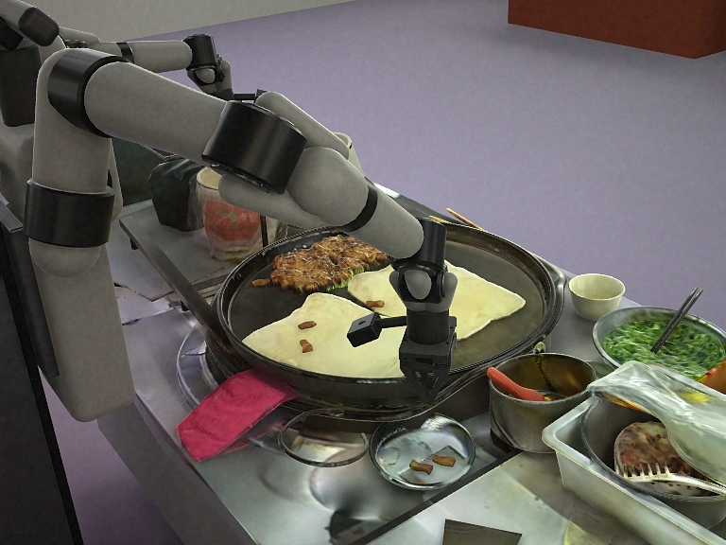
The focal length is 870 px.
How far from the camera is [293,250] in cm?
172.5

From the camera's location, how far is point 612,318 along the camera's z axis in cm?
147.8

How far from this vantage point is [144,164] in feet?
7.050

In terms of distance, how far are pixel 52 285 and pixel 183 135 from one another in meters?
0.364

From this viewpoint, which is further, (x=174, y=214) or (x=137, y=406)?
(x=174, y=214)

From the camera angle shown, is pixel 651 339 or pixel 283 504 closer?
pixel 283 504

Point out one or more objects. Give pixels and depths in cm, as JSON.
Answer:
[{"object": "cream cup", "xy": [588, 292], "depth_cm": 161.4}, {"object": "pink towel", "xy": [229, 409], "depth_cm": 131.3}, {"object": "translucent plastic bag", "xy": [688, 422], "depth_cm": 105.6}, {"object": "round steel dish", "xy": [425, 444], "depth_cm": 126.8}]

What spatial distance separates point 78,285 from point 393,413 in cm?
47.4

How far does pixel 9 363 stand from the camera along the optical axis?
3.705 ft

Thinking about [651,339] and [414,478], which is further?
[651,339]

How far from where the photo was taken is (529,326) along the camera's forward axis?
143.1cm

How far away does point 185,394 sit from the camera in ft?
4.615

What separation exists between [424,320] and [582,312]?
53.5 centimetres

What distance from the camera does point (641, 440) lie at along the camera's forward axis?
1112mm

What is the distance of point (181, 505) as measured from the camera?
1.858m

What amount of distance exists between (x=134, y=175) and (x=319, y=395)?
3.473 ft

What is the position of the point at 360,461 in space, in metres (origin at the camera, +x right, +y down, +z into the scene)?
(-0.003, 0.271, 1.246)

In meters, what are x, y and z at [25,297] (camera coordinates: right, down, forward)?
(-0.433, 0.032, 1.110)
